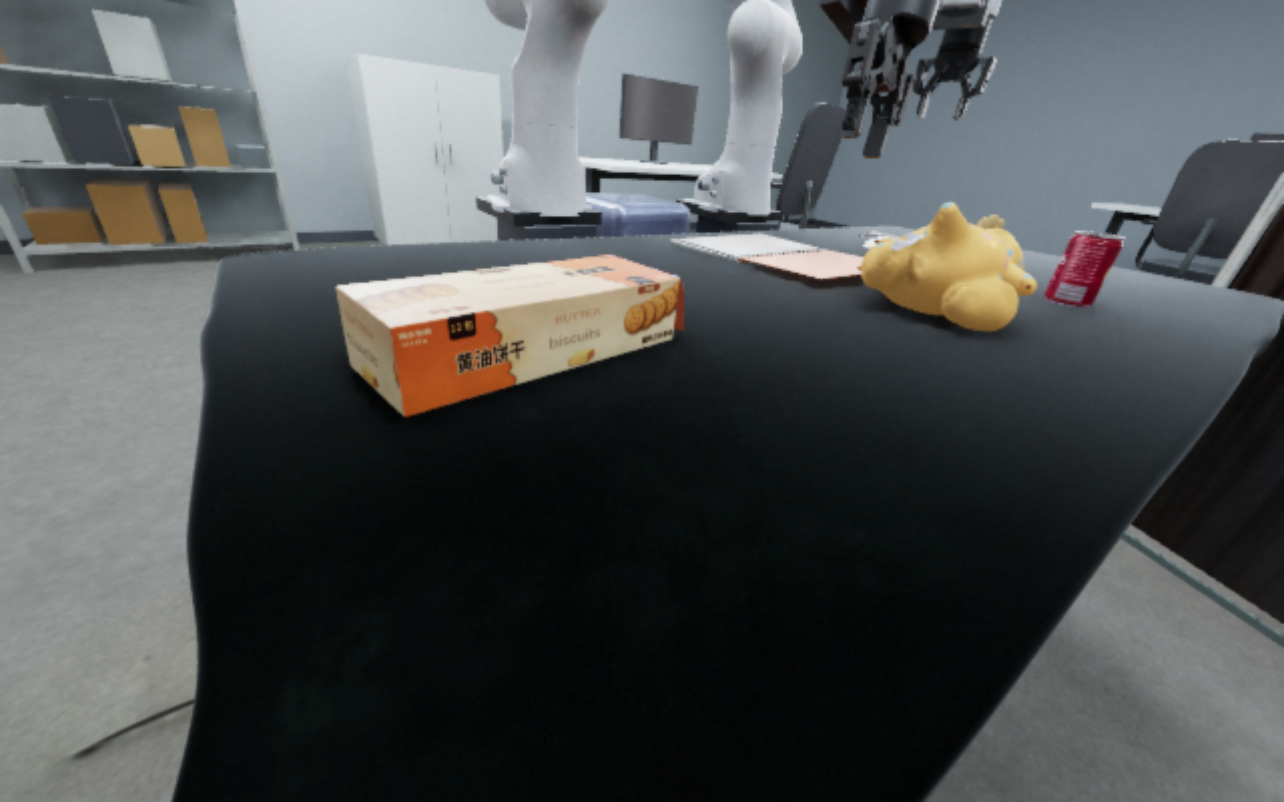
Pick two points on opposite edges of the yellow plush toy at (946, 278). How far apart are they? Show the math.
Physical size ≈ 9.7 cm
Endpoints: (934, 314), (966, 220)
Size in pixels = sqrt((966 - 934)^2 + (314 - 220)^2) = 99 px
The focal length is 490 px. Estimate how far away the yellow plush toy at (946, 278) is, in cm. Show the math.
Depth = focal length * physical size / size in pixels = 490 * 9.7 / 99 = 48.0 cm
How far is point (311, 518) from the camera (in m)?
0.201
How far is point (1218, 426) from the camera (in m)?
0.924
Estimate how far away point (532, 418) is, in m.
0.285
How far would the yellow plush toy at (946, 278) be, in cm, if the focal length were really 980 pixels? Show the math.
Depth = focal length * physical size / size in pixels = 980 * 9.7 / 99 = 96.0 cm
